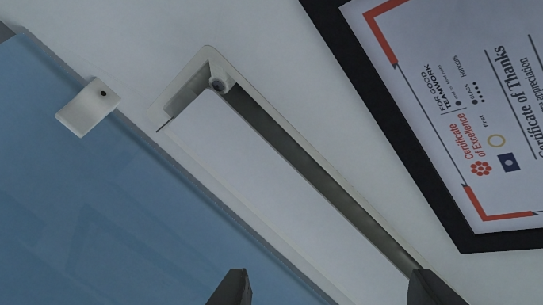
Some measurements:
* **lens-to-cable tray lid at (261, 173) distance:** 430 mm
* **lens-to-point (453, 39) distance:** 257 mm
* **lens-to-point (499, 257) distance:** 368 mm
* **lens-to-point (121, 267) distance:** 414 mm
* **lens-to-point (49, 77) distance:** 440 mm
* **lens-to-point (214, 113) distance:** 401 mm
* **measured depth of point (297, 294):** 512 mm
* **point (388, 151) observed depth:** 346 mm
